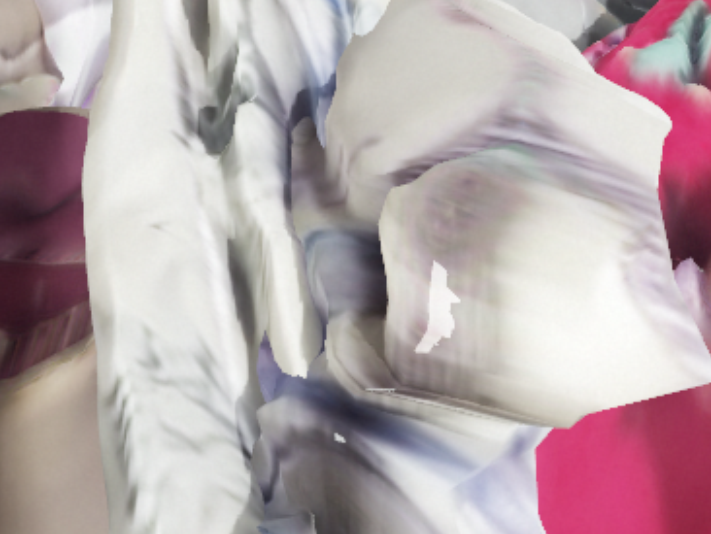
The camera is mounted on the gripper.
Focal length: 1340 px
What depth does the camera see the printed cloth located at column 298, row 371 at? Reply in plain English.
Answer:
The camera depth at the printed cloth located at column 298, row 371 is 148 millimetres.
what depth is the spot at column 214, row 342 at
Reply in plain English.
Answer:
The z-distance from the camera to the spot at column 214, row 342 is 152 millimetres.
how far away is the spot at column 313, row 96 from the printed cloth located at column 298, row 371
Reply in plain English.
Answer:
From the printed cloth located at column 298, row 371 to the spot at column 313, row 96 it is 37 millimetres.
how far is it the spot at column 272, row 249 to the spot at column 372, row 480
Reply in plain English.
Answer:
The actual distance between the spot at column 272, row 249 and the spot at column 372, row 480 is close to 31 millimetres.
